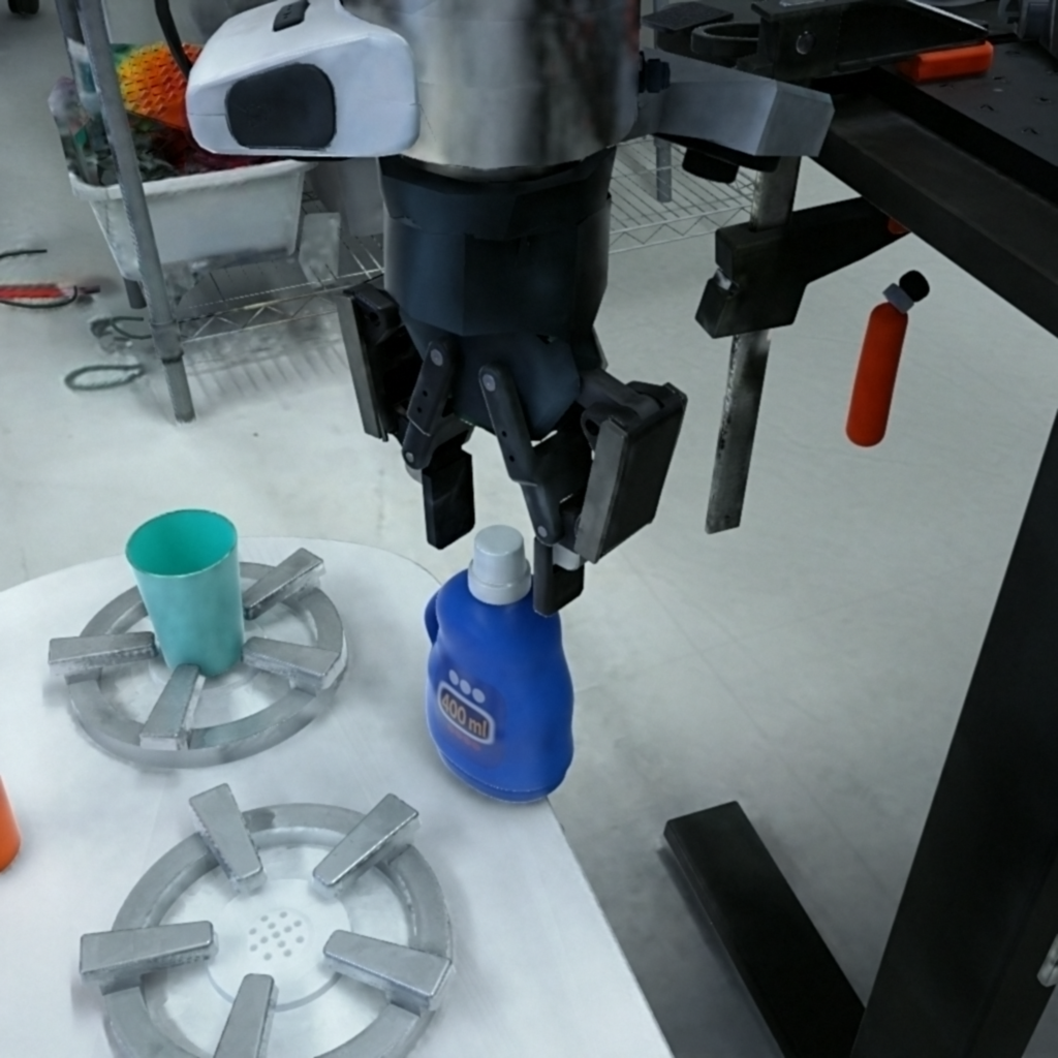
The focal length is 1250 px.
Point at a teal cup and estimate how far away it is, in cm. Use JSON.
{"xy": [175, 566], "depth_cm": 59.0}
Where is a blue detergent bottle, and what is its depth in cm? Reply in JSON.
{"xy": [512, 694], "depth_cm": 50.2}
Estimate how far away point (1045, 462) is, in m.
0.530
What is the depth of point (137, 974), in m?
0.459
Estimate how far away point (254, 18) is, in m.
0.375
